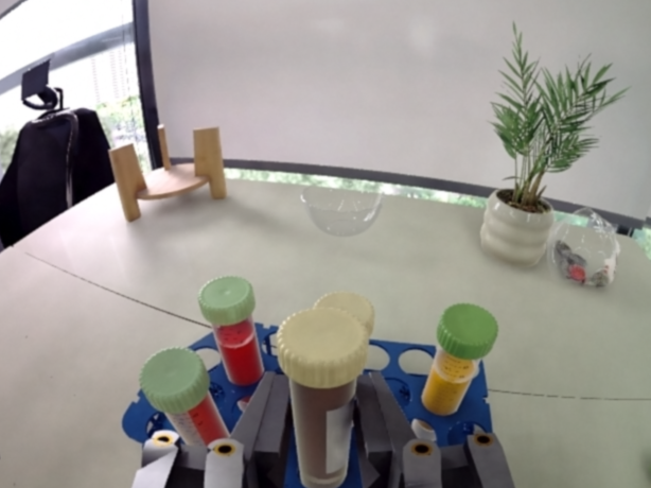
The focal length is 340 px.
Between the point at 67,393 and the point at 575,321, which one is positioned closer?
the point at 67,393

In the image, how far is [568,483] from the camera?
0.539 feet

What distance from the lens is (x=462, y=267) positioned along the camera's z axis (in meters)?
0.418

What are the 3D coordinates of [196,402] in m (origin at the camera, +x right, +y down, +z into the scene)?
(-0.060, 0.073, 0.136)

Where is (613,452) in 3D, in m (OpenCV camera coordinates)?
(0.248, 0.178, 0.173)

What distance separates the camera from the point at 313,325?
0.407ft

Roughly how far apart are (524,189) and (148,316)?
0.502 metres

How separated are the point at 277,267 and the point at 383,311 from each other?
0.485ft

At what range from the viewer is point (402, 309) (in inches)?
13.94

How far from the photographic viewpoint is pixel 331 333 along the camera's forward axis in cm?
12.0

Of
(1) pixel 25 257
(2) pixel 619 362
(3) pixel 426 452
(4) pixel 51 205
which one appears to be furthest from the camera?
(4) pixel 51 205

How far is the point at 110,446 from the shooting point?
0.200m

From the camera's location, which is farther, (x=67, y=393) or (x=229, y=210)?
(x=229, y=210)

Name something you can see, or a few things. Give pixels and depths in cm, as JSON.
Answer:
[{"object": "red test tube", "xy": [240, 367], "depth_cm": 20.9}, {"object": "wooden stand", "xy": [205, 156], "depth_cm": 57.0}, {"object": "green plant", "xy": [510, 228], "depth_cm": 39.5}]

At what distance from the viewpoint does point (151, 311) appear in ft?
1.136

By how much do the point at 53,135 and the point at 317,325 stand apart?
1184mm

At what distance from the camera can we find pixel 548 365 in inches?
10.61

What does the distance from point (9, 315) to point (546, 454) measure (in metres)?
0.632
